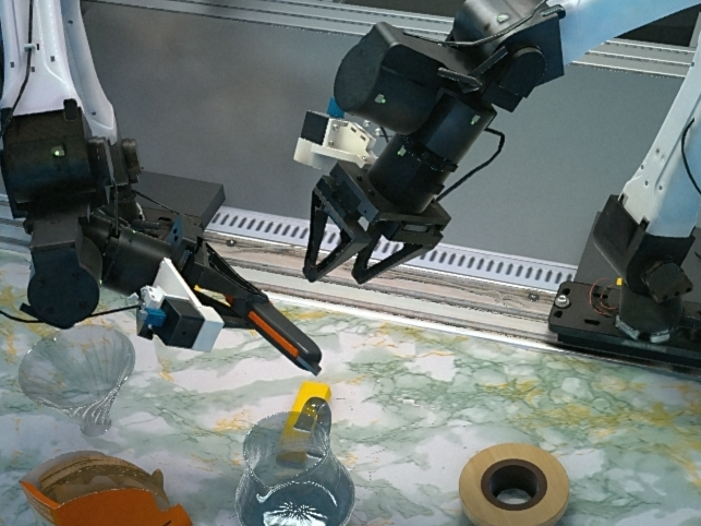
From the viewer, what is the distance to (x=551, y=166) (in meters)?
1.576

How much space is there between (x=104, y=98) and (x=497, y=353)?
0.483 meters

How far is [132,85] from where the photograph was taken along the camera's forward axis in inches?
69.87

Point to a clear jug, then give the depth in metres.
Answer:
(302, 467), 1.248 metres

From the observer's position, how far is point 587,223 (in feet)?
4.895

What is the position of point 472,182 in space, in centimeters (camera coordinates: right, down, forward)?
(14.5, -9.5, 156.4)

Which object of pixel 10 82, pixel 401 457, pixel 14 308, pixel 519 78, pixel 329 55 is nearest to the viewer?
pixel 519 78

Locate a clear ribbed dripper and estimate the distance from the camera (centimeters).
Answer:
[75,374], 130.8 centimeters

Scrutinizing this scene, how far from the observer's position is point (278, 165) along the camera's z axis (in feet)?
5.309

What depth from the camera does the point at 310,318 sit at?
4.637 ft

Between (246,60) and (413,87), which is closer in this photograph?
(413,87)

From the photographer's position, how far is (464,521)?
119.4cm

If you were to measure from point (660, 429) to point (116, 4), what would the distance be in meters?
1.092

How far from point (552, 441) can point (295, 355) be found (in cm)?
27.6

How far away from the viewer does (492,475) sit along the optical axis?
1196mm

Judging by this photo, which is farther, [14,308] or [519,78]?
[14,308]

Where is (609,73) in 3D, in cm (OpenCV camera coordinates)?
(33.7, -24.6, 171.4)

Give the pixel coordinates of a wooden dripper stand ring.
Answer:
(516, 521)

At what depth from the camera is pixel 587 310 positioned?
1.348 meters

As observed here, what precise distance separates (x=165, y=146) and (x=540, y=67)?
2.461 ft
